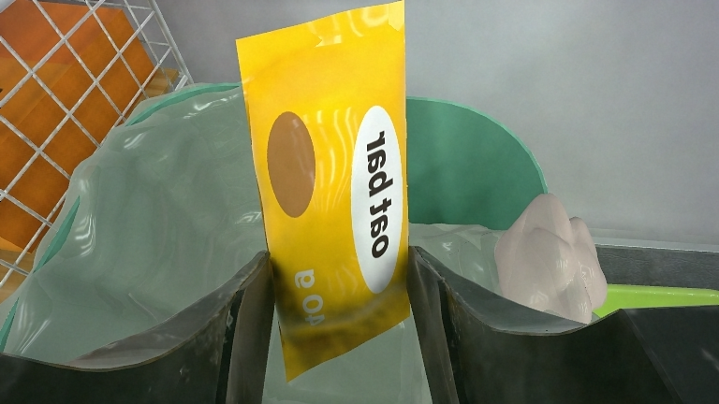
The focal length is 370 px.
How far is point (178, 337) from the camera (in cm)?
7.6
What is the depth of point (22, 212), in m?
0.161
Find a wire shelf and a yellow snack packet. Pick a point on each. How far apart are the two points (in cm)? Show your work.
Wire shelf: pixel (9, 280), depth ~ 16.1 cm
Yellow snack packet: pixel (329, 279), depth ~ 12.6 cm
Offset across the image ~ 14.2 cm
Depth offset = 16.1 - 12.6 = 3.5 cm
Distance = sqrt(offset across the image**2 + depth offset**2) = sqrt(14.2**2 + 3.5**2) = 14.6 cm
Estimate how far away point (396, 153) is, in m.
0.129
